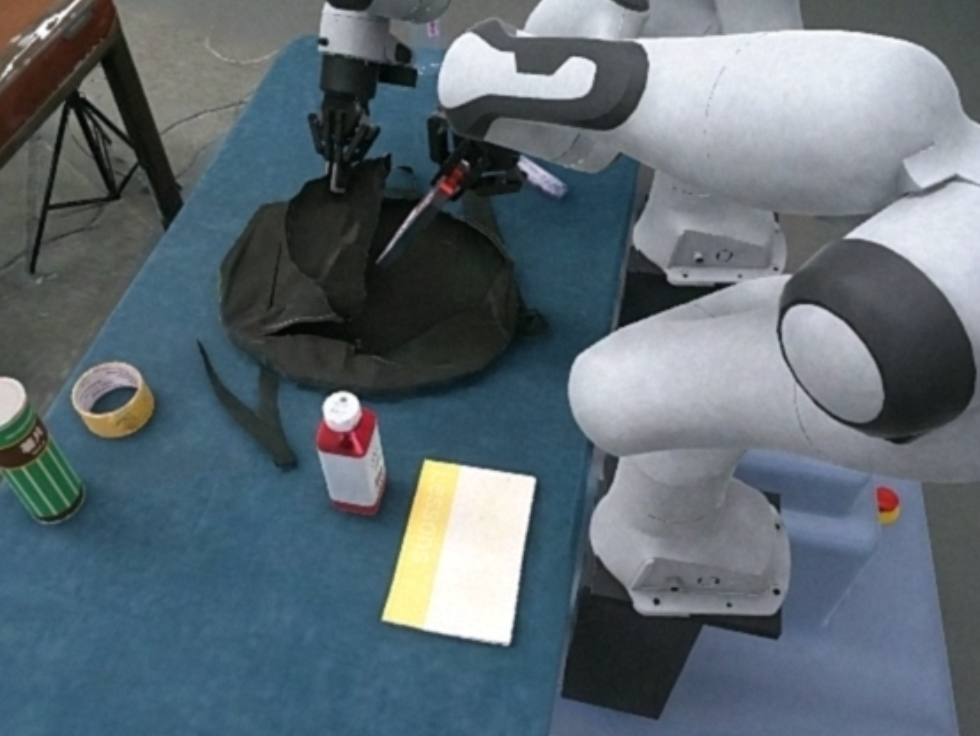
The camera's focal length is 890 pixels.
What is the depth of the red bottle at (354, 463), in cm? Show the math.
Physical size ≈ 6.9 cm
Opposite edges: (324, 469), (381, 458)
Apparent size = √((381 - 324)² + (469 - 458)²) = 58 px
Distance = focal length × physical size / apparent size = 890 × 6.9 / 58 = 105.9 cm
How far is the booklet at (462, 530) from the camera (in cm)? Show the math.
Physical size ≈ 20.8 cm
Opposite edges: (445, 634), (473, 467)
Apparent size = √((473 - 445)² + (634 - 467)²) = 169 px
Distance = focal length × physical size / apparent size = 890 × 20.8 / 169 = 109.5 cm
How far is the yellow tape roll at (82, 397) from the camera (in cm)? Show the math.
Physical size ≈ 9.8 cm
Opposite edges: (95, 368), (131, 431)
Apparent size = √((131 - 95)² + (431 - 368)²) = 73 px
Distance = focal length × physical size / apparent size = 890 × 9.8 / 73 = 119.5 cm
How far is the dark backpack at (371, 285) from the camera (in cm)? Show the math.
Physical size ≈ 44.1 cm
Opposite edges: (238, 348), (498, 226)
Apparent size = √((498 - 238)² + (348 - 226)²) = 287 px
Distance = focal length × physical size / apparent size = 890 × 44.1 / 287 = 136.8 cm
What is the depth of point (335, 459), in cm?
98.6
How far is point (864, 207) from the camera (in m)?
0.483
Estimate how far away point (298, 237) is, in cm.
114.3
